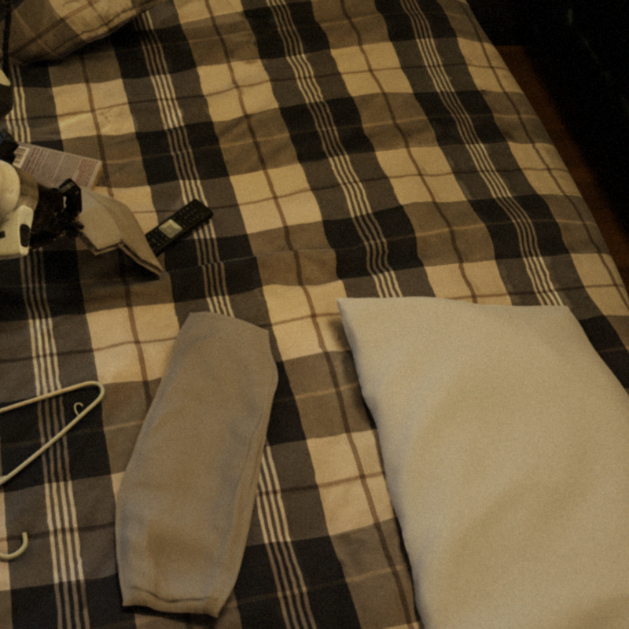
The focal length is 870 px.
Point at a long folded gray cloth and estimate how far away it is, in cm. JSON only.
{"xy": [188, 473], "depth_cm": 132.0}
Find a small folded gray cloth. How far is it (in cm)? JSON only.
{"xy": [111, 230], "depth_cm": 141.4}
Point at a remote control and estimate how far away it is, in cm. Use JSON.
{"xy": [173, 234], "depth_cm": 159.1}
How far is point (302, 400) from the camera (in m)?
1.428
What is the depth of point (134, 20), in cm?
195.0
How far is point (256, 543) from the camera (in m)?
1.283
